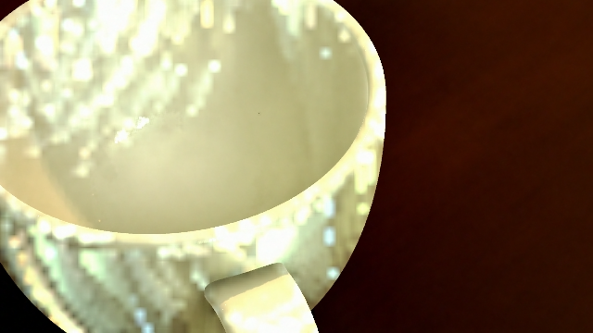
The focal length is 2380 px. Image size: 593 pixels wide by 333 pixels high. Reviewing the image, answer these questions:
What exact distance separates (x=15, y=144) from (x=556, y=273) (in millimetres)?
140

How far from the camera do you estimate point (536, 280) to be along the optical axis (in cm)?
60.1

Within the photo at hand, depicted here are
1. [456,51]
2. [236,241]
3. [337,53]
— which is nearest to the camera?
[236,241]

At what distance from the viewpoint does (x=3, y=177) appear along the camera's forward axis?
58.2cm

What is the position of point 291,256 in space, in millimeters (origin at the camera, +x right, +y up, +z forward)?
(-1, -20, 537)

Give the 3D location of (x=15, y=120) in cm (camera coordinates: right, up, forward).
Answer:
(-7.0, 1.1, 59.0)

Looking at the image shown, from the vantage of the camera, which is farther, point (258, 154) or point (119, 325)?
point (258, 154)

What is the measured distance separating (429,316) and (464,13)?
0.392 feet

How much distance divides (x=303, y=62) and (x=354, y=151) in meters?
0.061

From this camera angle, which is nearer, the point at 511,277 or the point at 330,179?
the point at 330,179

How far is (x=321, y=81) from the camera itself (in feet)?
1.945

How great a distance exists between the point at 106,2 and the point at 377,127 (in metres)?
0.089

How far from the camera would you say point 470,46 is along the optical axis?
0.669 m

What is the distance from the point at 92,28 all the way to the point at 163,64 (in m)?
0.022

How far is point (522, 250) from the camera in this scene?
60.9 cm

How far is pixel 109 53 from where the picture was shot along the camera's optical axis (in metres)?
0.605

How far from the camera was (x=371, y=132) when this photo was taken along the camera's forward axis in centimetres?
54.5

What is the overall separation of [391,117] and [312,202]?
0.122 m

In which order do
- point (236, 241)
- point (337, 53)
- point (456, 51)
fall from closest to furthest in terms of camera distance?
point (236, 241)
point (337, 53)
point (456, 51)

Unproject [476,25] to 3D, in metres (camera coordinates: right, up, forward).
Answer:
(0.051, 0.040, 0.676)

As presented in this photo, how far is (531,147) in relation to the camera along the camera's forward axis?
2.091 feet

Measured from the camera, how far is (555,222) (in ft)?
2.021
